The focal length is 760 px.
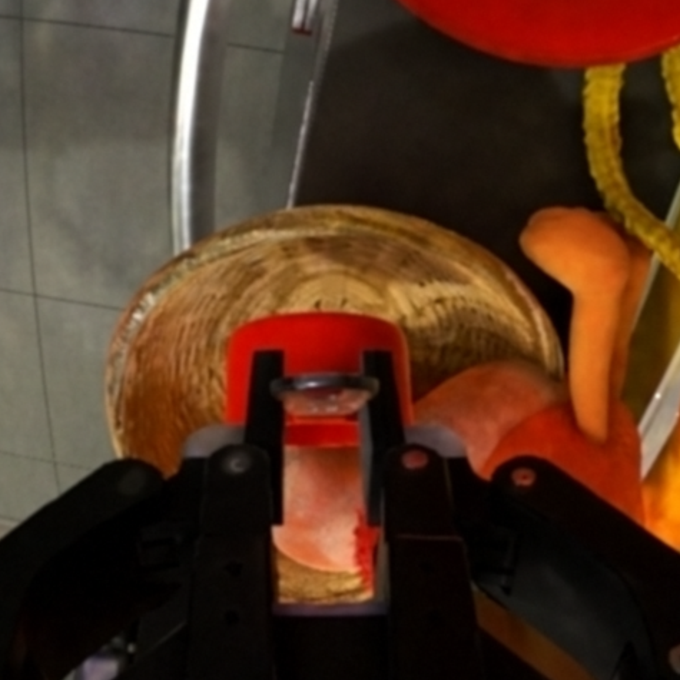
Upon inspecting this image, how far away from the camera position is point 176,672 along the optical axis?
0.095m

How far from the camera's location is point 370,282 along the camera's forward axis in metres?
0.301

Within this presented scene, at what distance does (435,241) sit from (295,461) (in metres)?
0.125

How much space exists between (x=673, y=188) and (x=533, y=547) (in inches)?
8.12

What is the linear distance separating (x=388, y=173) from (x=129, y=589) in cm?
18.9

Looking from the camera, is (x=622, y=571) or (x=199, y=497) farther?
(x=199, y=497)

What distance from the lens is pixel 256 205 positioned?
1309 mm

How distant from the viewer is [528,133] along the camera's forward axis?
260mm

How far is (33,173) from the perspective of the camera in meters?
1.252

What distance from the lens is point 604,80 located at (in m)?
0.234

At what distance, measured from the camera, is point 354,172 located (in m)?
0.272

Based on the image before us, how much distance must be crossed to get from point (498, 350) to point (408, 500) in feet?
0.599

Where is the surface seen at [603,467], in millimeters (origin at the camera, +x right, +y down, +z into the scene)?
(89, 45, 245)

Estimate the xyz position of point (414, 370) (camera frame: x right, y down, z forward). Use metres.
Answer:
(0.033, 0.013, 0.334)

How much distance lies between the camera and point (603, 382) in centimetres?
24.2
